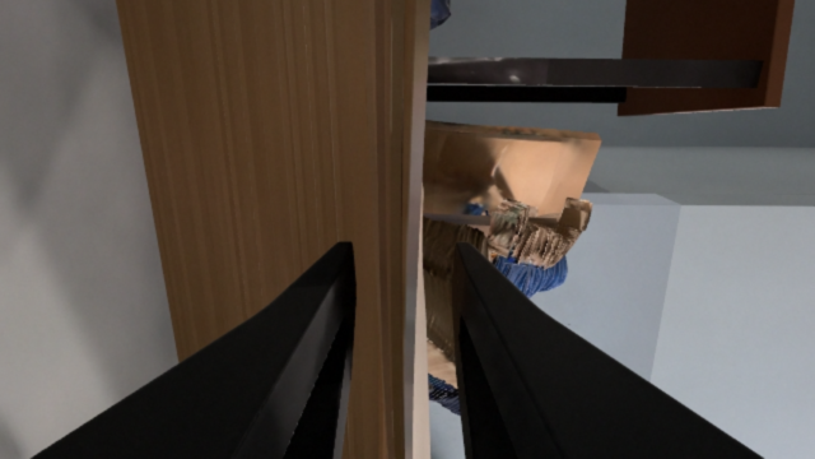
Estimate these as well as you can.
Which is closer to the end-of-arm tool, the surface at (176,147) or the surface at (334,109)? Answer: The surface at (334,109).
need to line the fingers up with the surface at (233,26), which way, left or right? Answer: Left.
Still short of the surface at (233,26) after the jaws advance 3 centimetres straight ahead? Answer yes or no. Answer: Yes.
